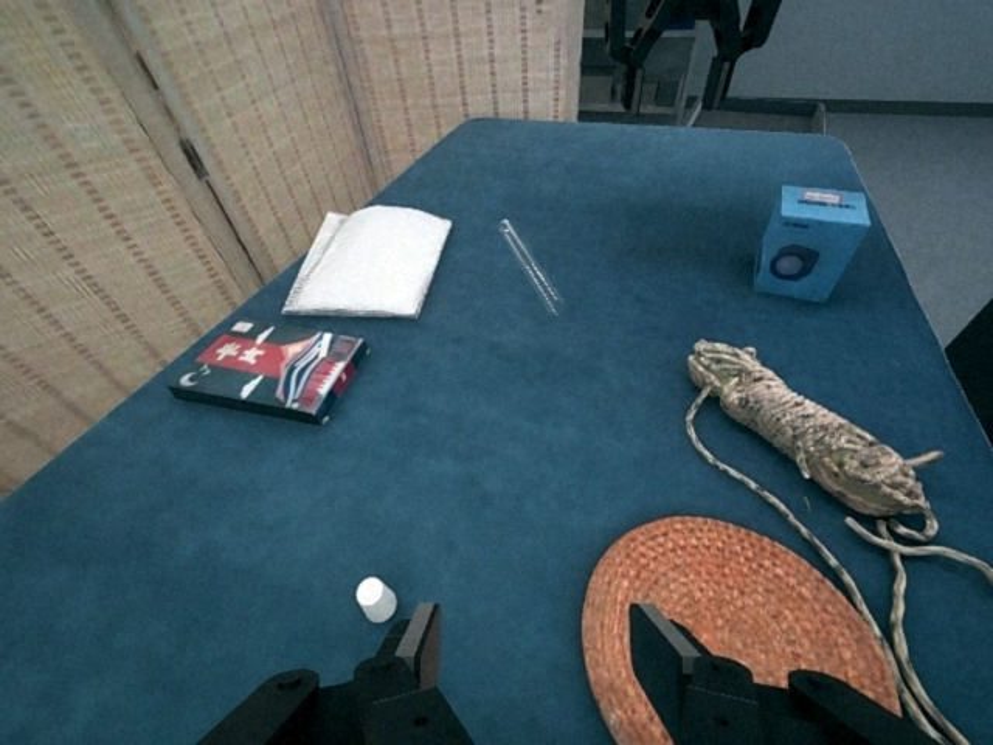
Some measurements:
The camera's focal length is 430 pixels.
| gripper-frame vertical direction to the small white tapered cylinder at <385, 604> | down |
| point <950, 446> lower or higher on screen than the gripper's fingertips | higher |
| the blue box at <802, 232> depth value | 41.1 centimetres |
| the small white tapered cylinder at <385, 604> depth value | 25.5 centimetres |
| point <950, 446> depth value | 32.5 centimetres |
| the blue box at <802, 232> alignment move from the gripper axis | 27.9 centimetres to the right; 25.4 centimetres up |
